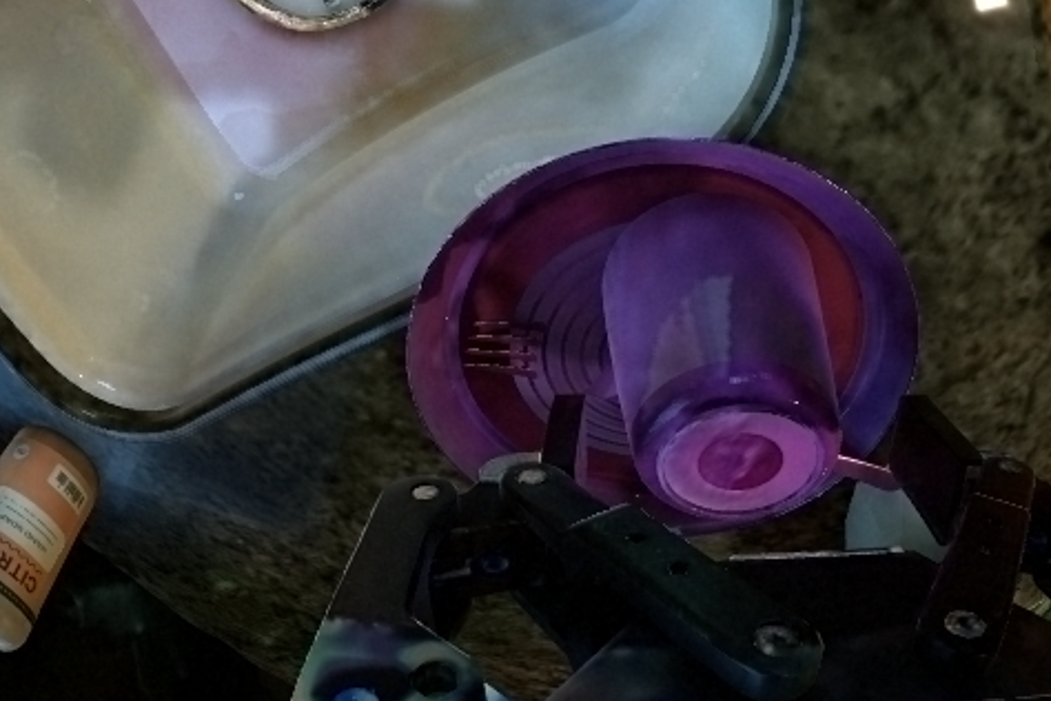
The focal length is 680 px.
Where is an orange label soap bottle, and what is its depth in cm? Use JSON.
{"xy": [3, 549], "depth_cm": 24.2}
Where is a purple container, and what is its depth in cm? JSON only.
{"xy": [746, 367], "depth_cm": 16.0}
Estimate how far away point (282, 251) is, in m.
0.347
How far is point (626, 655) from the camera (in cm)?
8.2
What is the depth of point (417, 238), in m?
0.277
